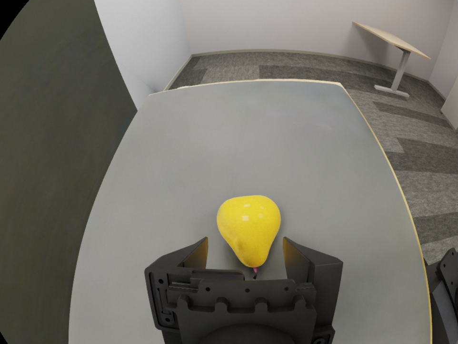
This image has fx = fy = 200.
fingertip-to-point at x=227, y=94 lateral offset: Left 0.045 m.
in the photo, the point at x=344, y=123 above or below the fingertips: Above.
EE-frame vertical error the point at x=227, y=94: Up 0.298 m.
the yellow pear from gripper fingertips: 0.021 m.
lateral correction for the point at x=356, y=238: Right 0.164 m.
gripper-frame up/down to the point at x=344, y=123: Up 0.201 m.
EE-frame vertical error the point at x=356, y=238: Down 0.021 m.
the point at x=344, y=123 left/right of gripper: Right.
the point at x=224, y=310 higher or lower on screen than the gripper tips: Lower.
